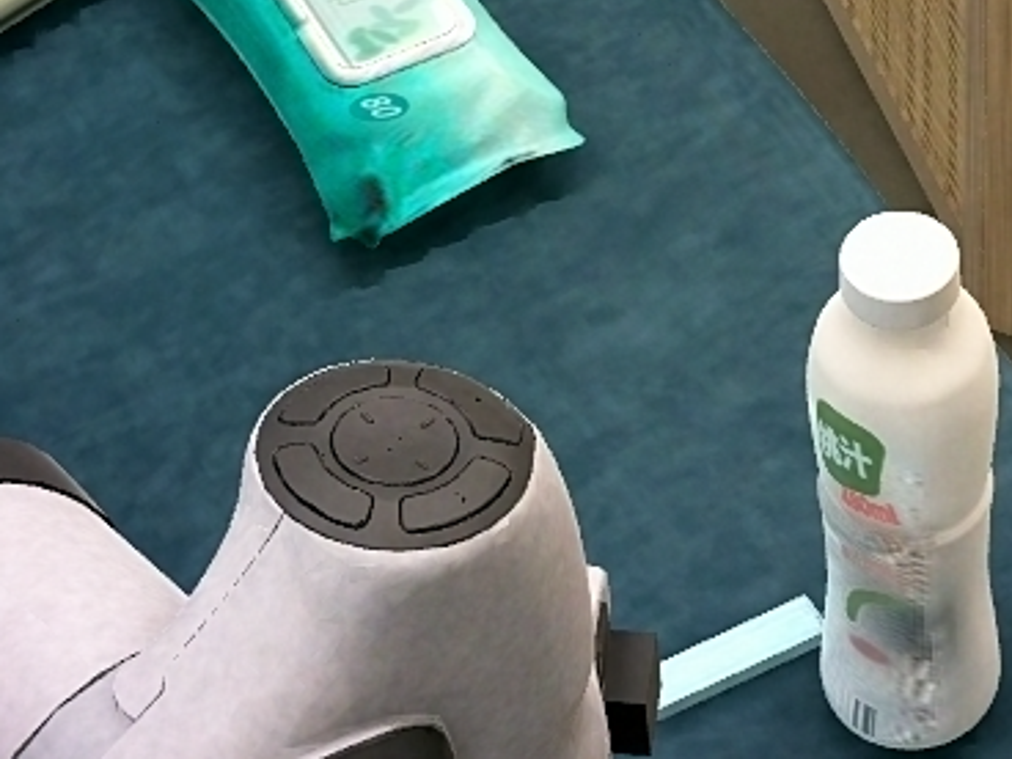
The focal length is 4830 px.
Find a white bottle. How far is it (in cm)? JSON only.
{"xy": [875, 455], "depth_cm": 161.5}
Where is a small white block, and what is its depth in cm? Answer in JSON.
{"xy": [708, 669], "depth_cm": 176.0}
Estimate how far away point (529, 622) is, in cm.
120.7
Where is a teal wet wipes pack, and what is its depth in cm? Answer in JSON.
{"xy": [336, 72], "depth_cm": 190.4}
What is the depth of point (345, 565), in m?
1.173
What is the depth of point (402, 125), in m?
1.899
